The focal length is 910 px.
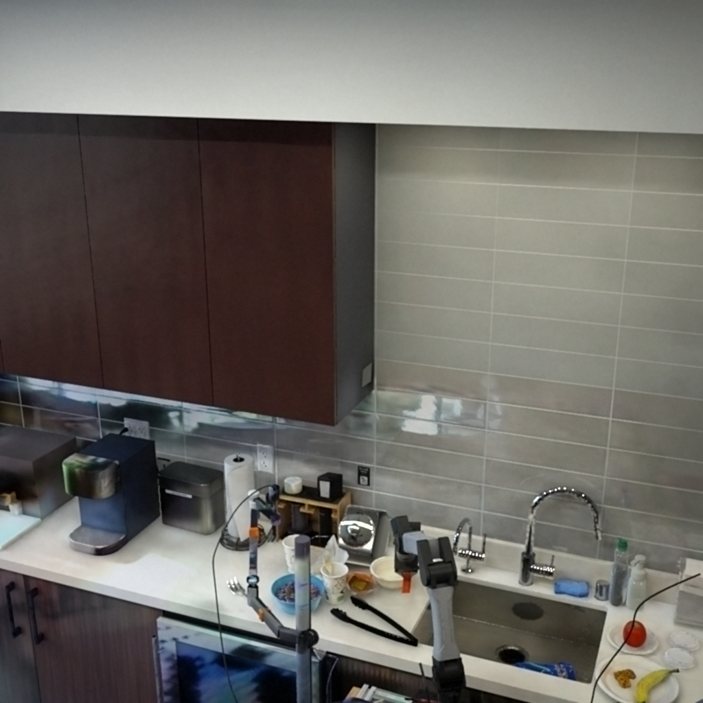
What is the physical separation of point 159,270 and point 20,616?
4.660 ft

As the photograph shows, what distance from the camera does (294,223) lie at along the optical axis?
2.70 meters

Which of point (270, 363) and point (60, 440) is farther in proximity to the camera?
point (60, 440)

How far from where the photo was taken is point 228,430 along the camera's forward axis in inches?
136.23

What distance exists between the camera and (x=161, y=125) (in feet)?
9.08

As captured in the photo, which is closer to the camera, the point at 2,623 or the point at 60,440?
the point at 2,623

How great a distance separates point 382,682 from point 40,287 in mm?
1743

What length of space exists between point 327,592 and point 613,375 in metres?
1.16

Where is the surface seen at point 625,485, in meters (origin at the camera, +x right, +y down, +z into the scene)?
(0.885, 0.434, 2.933)

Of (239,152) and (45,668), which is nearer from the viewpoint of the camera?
(239,152)

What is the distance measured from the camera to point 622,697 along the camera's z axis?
8.351 feet

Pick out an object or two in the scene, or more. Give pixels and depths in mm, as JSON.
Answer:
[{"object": "steel bin", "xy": [186, 510], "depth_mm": 3400}, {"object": "white cup lid", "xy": [678, 659], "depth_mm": 2692}, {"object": "coffee brewer", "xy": [123, 464], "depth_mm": 3263}]

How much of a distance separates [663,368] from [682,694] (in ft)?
3.09

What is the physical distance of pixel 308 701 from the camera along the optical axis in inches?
89.07

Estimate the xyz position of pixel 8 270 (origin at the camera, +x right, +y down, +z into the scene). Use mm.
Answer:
(-1198, -284, 3168)

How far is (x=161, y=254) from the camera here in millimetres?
2909

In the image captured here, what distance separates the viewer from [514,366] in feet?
9.68

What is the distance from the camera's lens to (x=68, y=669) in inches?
130.48
